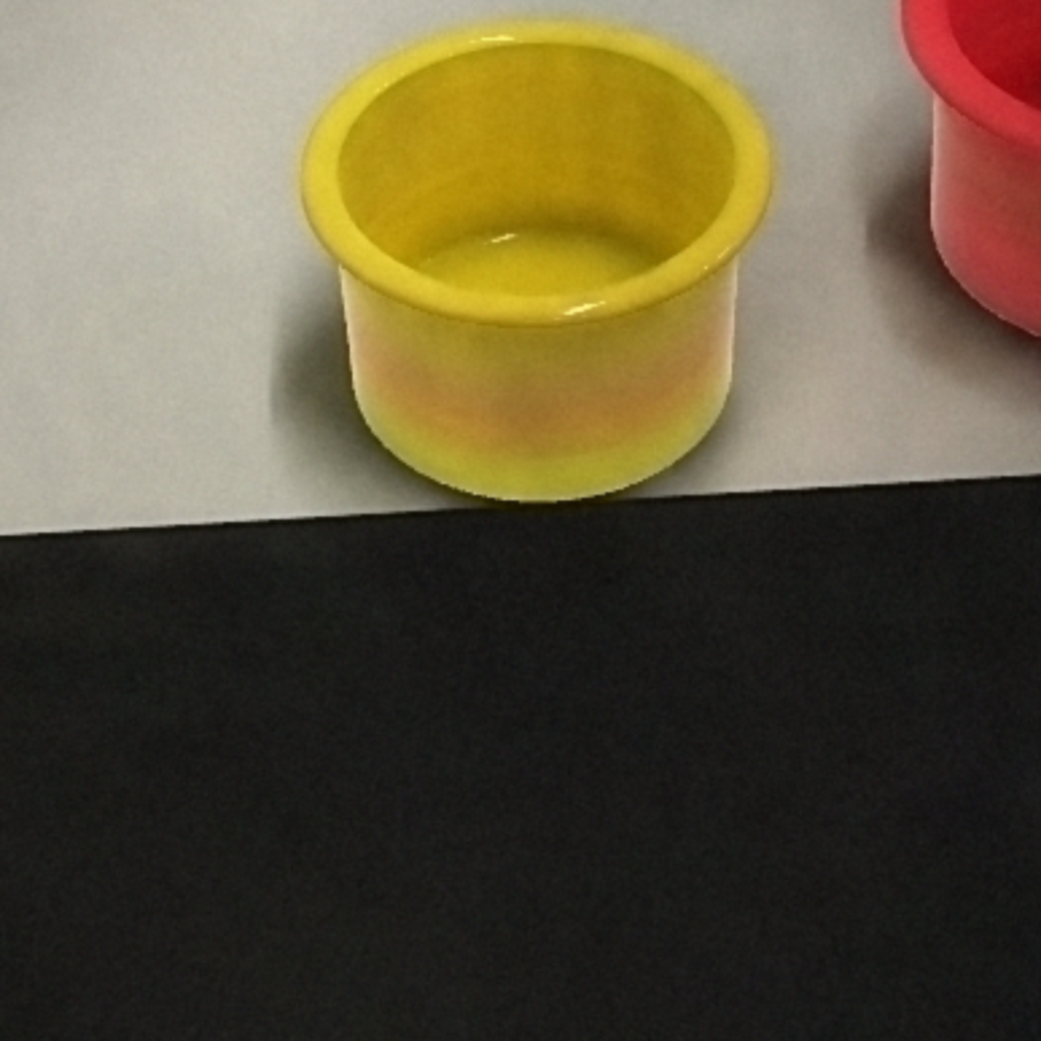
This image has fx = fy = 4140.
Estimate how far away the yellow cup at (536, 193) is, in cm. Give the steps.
Physical span ≈ 6.9 cm
Edges: (536, 22), (536, 500)
Span in the image = 500 − 22 = 478 px
Depth = focal length × physical span / span in the image = 4140 × 6.9 / 478 = 59.8 cm
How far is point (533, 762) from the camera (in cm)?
39.0
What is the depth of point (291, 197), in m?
0.621
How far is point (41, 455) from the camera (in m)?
0.581
